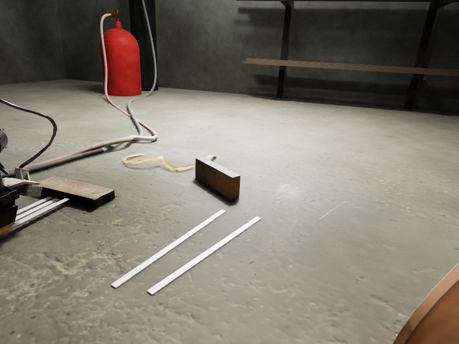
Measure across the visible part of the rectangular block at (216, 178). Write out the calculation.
Physical size ≈ 7.3 cm
Edges: (212, 187), (222, 166)
Size in the image = √((222 − 212)² + (187 − 166)²) = 23 px
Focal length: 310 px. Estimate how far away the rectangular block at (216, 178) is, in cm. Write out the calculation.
Distance = focal length × physical size ÷ size in the image = 310 × 7.3 ÷ 23 = 98.4 cm
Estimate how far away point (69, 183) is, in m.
0.857
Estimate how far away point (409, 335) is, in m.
0.176
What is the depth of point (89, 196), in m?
0.792
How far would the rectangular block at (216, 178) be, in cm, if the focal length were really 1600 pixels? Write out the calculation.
Distance = focal length × physical size ÷ size in the image = 1600 × 7.3 ÷ 23 = 507.8 cm
